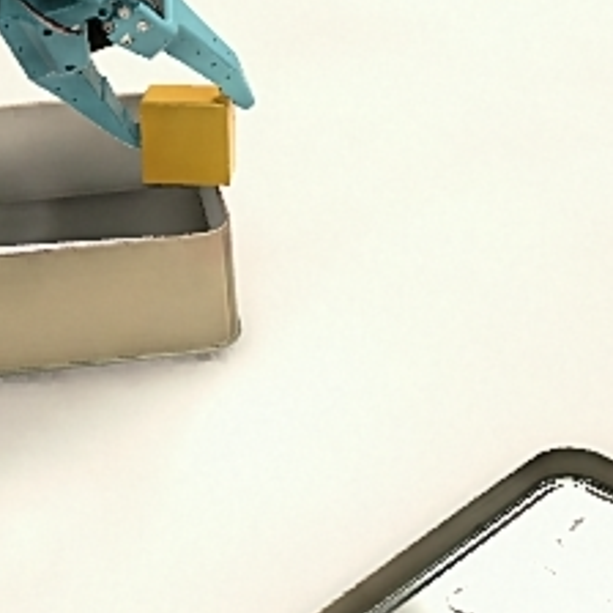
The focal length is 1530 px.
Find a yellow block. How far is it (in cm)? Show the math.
Pixel: (192, 132)
Edges: (187, 85), (187, 183)
Apparent size = 183 - 85 = 98 px
Real size: about 4.4 cm
Distance from the camera = focal length * real size / apparent size = 1530 * 4.4 / 98 = 68.7 cm
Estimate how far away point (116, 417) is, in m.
0.653
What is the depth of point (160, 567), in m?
0.565
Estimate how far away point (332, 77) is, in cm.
97.9
